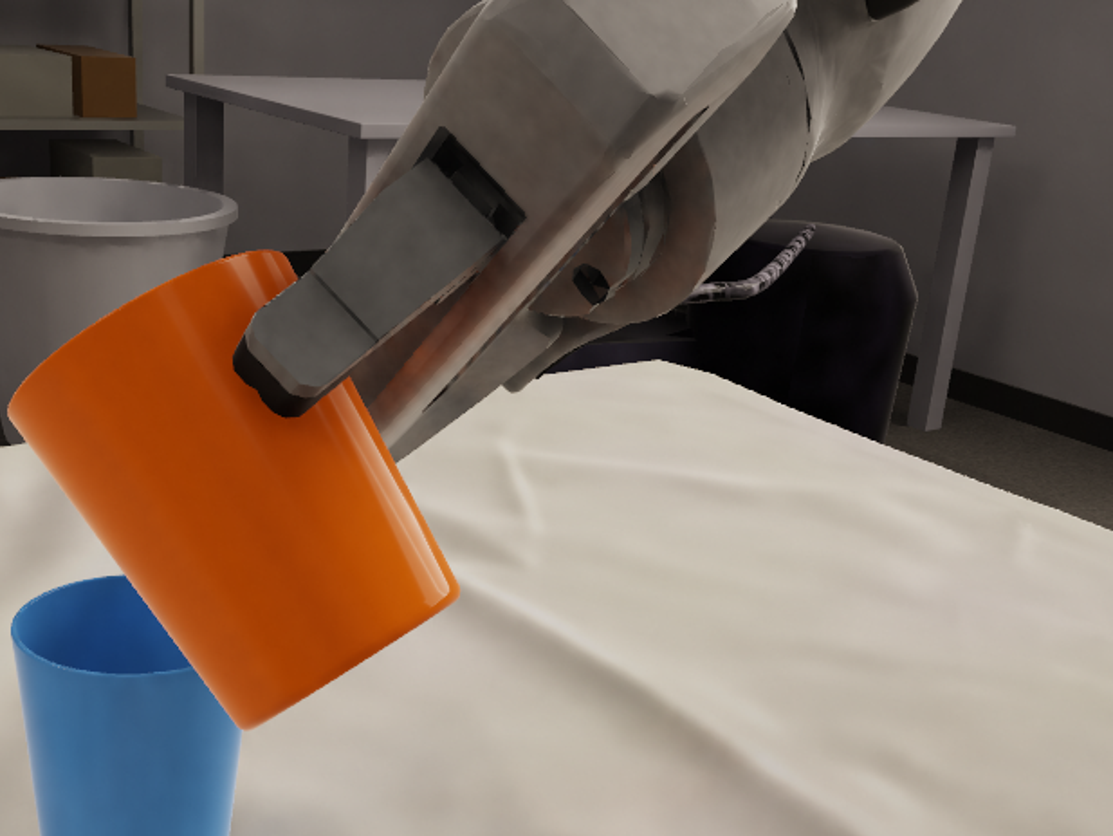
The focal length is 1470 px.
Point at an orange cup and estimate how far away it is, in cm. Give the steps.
Pixel: (276, 598)
Edges: (126, 303), (355, 666)
Size in pixels = sqrt((355 - 126)^2 + (666 - 303)^2) = 429 px
Actual size: about 7.8 cm
Depth = focal length * actual size / size in pixels = 1470 * 7.8 / 429 = 26.7 cm
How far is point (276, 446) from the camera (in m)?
0.273
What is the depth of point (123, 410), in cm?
26.9
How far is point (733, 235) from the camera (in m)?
0.358
